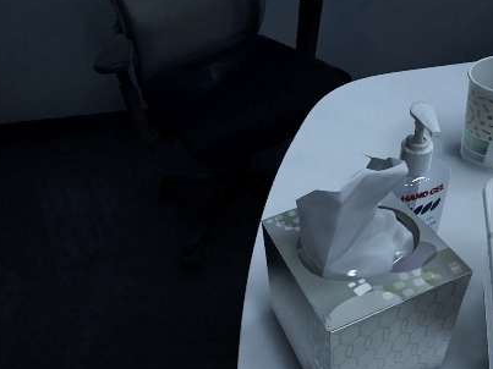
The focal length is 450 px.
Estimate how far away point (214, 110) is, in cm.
110.6
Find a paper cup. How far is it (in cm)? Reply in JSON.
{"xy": [487, 102], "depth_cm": 49.1}
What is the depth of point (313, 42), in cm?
130.1
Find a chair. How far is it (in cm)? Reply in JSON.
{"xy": [218, 109], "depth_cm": 110.8}
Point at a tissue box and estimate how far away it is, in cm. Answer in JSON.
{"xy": [341, 363], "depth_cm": 32.2}
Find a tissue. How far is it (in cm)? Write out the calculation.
Pixel: (344, 236)
Edge pixels: (299, 218), (393, 213)
Size in pixels = √((393 - 299)² + (218 - 213)²) = 94 px
True size ≈ 7.1 cm
Distance from the camera = focal length × true size / size in pixels = 450 × 7.1 / 94 = 34.0 cm
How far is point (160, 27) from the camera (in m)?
1.277
